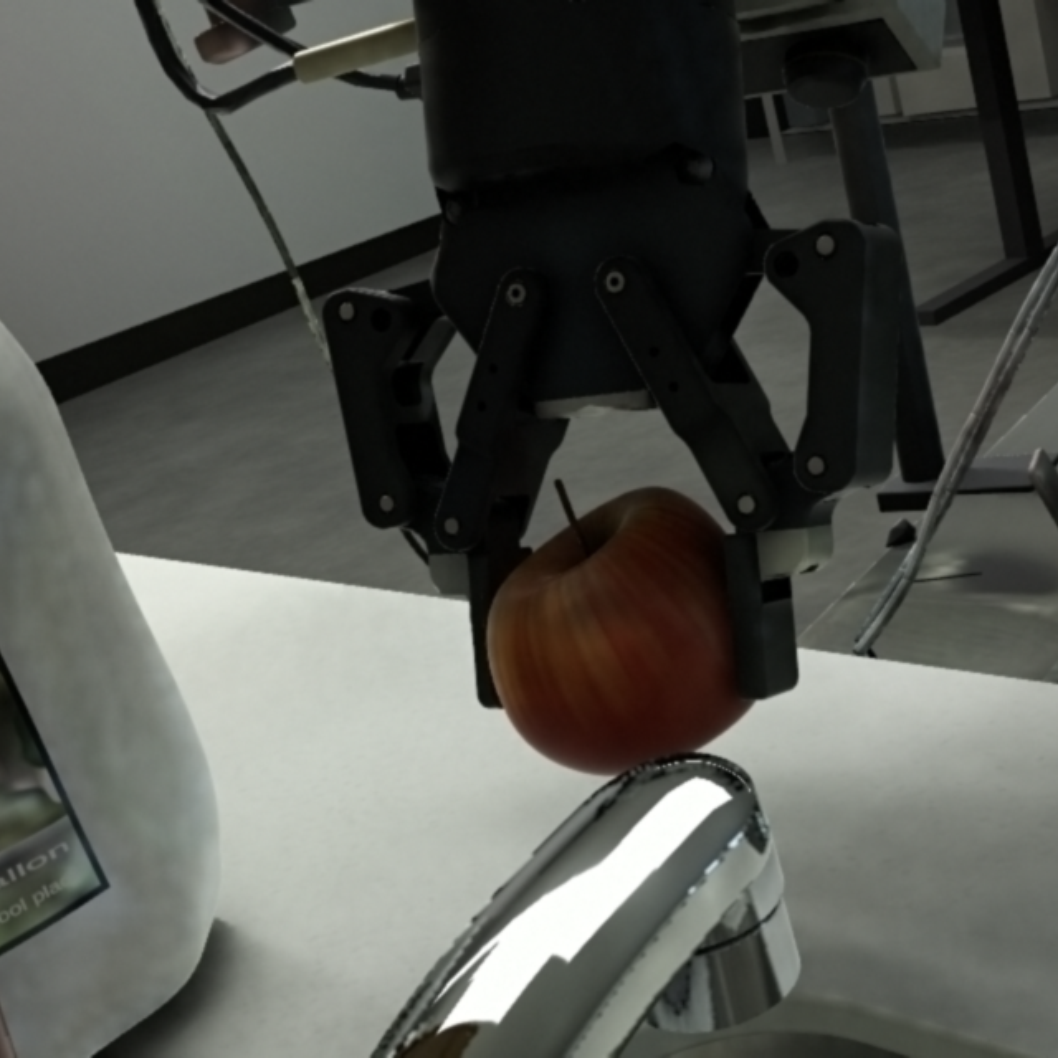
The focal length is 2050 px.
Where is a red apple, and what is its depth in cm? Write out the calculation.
Position in the image: (620, 582)
Endpoints: (488, 645), (728, 603)
Apparent size = √((728 − 488)² + (645 − 603)²) = 244 px
True size ≈ 5.6 cm
Depth = focal length × true size ÷ apparent size = 2050 × 5.6 ÷ 244 = 47.0 cm
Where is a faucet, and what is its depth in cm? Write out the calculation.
Position in the image: (590, 923)
Endpoints: (436, 961), (781, 868)
Apparent size = √((781 − 436)² + (961 − 868)²) = 357 px
True size ≈ 4.1 cm
Depth = focal length × true size ÷ apparent size = 2050 × 4.1 ÷ 357 = 23.5 cm
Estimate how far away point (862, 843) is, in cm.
51.9
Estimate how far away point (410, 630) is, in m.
0.75
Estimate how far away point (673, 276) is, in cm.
45.4
